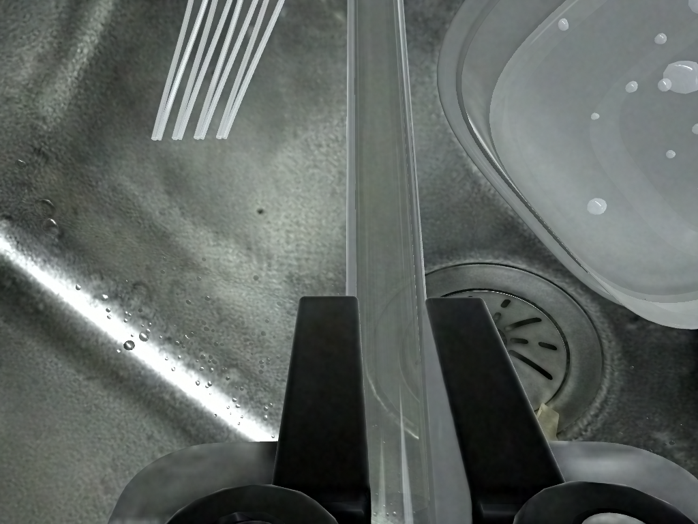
- depth margin the point at (628, 361) over the point at (439, 397): 25.0 cm
- the fork located at (269, 8) camera depth: 13.8 cm
- the fork located at (269, 8)–the point at (254, 327) distance: 22.9 cm
- the point at (254, 327) depth (from camera): 34.8 cm
- estimated depth of the point at (597, 334): 31.7 cm
